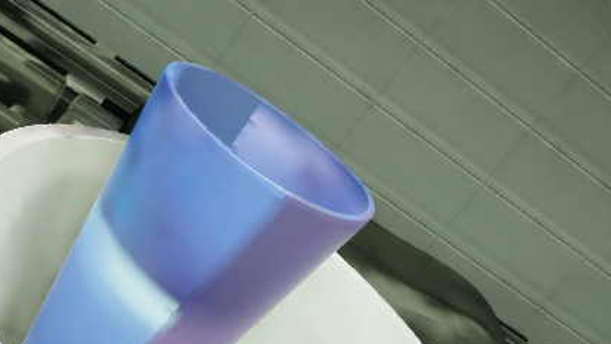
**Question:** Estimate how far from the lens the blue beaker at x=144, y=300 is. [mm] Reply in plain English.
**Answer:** Maybe 196 millimeters.

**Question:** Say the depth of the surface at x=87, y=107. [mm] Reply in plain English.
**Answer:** Around 407 millimeters.

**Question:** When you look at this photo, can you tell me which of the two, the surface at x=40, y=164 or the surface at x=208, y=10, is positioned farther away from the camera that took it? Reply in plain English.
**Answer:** That's the surface at x=208, y=10.

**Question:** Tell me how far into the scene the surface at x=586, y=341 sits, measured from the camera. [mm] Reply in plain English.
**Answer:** I'd say 578 millimeters.

